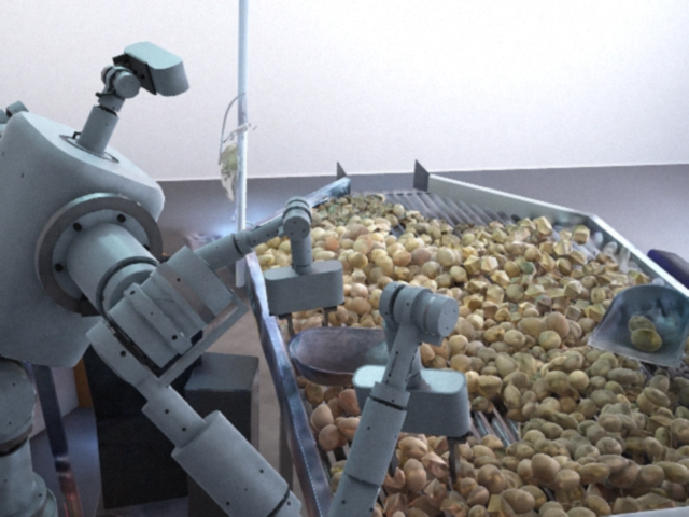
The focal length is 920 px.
What depth would a depth sensor at the camera report for the spot at [347, 516] (meters)? Roughly is fine. Digits only.
1.1

For the white pole at [243, 68] and the spot at [273, 419], whose distance to the camera is larger?
spot at [273, 419]

which one closer to camera, the spot at [82, 425] or the brown potato at [535, 327]?
brown potato at [535, 327]

From the camera, how far is the pinkish-beige potato at [559, 322] (meters)? Roughly is fine. Digits only.
1.9

Going by depth from the camera, is the spot at [519, 373] the nearer one relative to the spot at [467, 224]? Yes or no?
yes

What's the camera's distance to the spot at [46, 474] (meters)? Roughly is fine. Digits only.
2.9

